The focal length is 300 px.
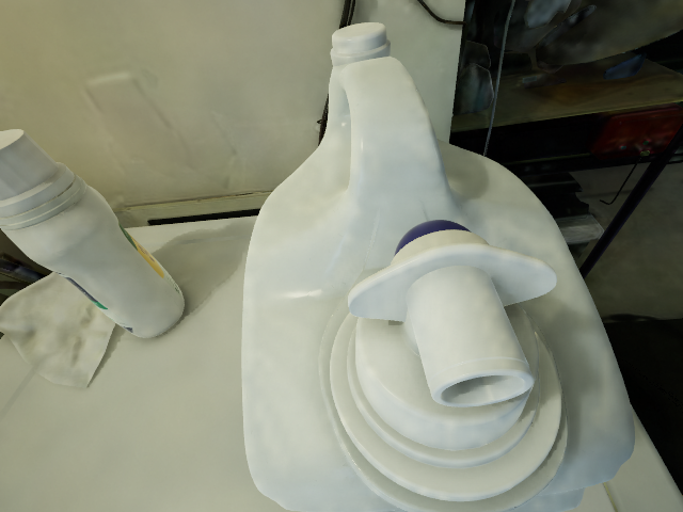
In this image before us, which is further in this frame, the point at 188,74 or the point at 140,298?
the point at 188,74

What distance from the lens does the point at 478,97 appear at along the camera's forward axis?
726 millimetres

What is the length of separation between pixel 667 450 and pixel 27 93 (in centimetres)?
187.9

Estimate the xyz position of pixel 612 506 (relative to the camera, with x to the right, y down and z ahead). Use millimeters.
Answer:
(186, 172, 209)

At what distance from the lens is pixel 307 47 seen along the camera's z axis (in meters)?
0.419

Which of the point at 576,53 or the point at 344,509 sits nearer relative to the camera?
the point at 344,509

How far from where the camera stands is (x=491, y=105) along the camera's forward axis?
0.768 meters

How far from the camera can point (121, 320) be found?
1.084 feet

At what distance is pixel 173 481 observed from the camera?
0.261 m

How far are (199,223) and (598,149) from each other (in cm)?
94.7

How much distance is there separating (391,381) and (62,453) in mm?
390

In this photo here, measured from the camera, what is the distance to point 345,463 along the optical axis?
0.090 meters

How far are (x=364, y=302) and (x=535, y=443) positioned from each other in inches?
2.13

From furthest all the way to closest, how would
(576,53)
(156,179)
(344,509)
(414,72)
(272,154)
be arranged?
1. (576,53)
2. (156,179)
3. (272,154)
4. (414,72)
5. (344,509)

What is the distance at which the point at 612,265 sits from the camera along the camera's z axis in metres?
1.495

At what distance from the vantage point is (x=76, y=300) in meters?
0.397

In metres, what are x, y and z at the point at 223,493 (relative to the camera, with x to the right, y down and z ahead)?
(-0.097, 0.195, 0.250)

